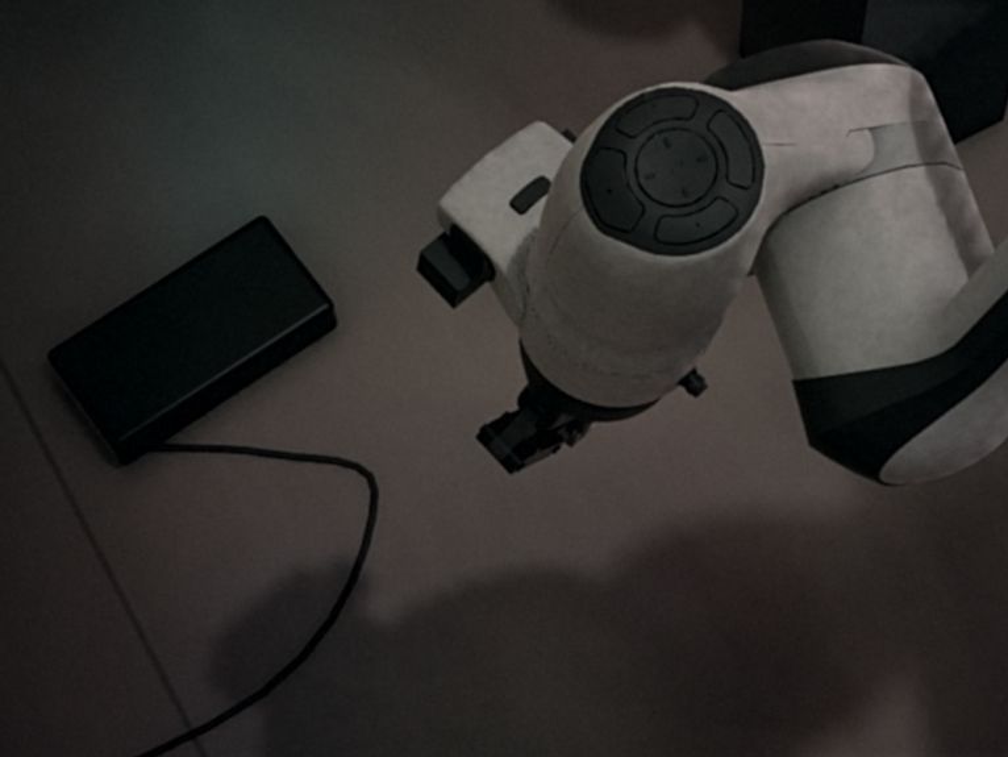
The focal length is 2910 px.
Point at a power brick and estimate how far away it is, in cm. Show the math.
Location: (219, 303)
Edge pixels: (82, 411), (305, 265)
Size in the image = √((305 − 82)² + (411 − 265)²) = 267 px
Physical size ≈ 18.1 cm
Distance = focal length × physical size / size in the image = 2910 × 18.1 / 267 = 197.3 cm
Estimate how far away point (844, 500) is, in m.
1.987
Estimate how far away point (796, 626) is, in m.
1.952
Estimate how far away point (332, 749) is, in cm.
191.4
